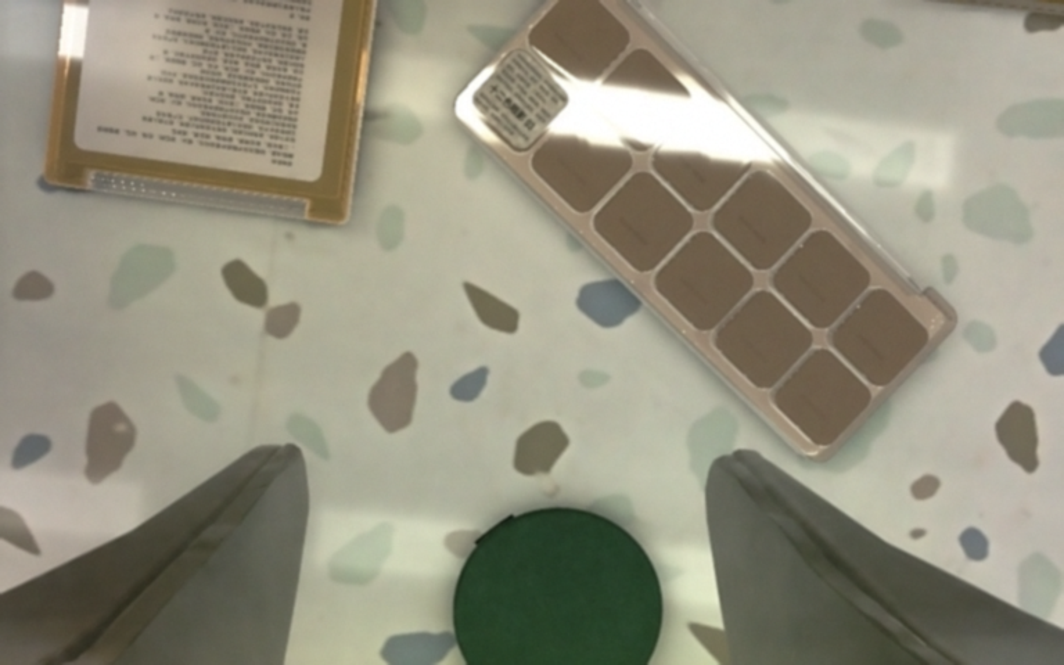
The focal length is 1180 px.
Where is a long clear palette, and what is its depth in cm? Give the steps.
Pixel: (588, 107)
Opposite edges: (518, 29), (893, 393)
Size in the image = √((893 - 518)² + (393 - 29)²) = 523 px
True size ≈ 12.9 cm
Depth = focal length · true size / size in the image = 1180 · 12.9 / 523 = 29.1 cm
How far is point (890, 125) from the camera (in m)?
0.302
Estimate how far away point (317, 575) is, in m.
0.300
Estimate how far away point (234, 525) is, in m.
0.115
